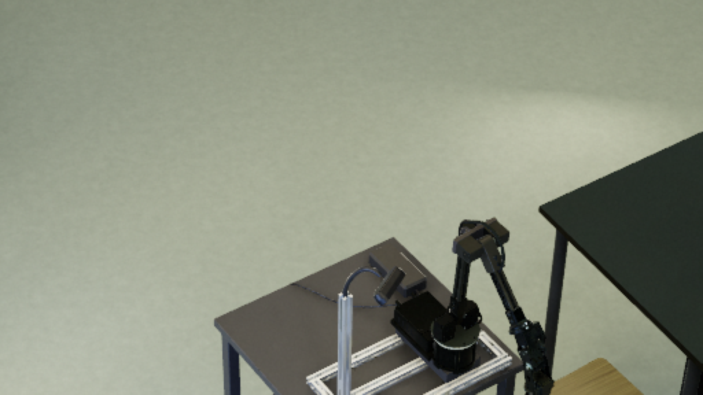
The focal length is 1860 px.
Give the 3D distance separating the spot at pixel 551,350 and the spot at pixel 407,372. Measure in metres. Roughly is fine. Answer in JSON. Answer: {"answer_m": 0.9}
Give the 3D distance separating the spot at pixel 456,386 and the spot at pixel 353,392. Measure in metres. Roughly is fine. Answer in JSON. Answer: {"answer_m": 0.2}
Give the 3D distance separating the spot at pixel 393,325 and the spot at pixel 507,386. Measure in metres. Roughly is fine. Answer in JSON. Answer: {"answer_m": 0.3}
